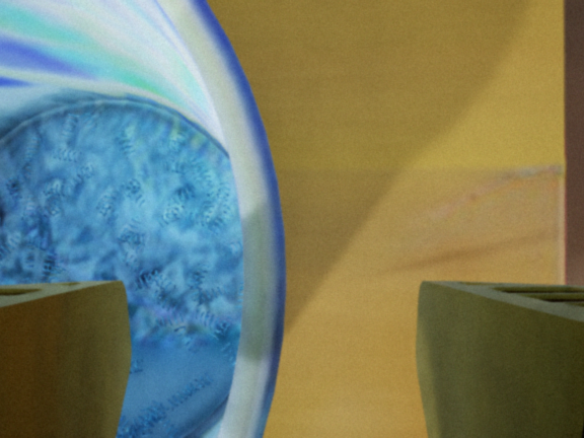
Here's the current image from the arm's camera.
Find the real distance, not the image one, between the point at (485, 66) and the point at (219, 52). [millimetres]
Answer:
roughly 132mm
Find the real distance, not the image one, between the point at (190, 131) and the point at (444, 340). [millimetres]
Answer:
roughly 147mm
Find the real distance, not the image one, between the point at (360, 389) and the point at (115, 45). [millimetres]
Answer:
roughly 129mm
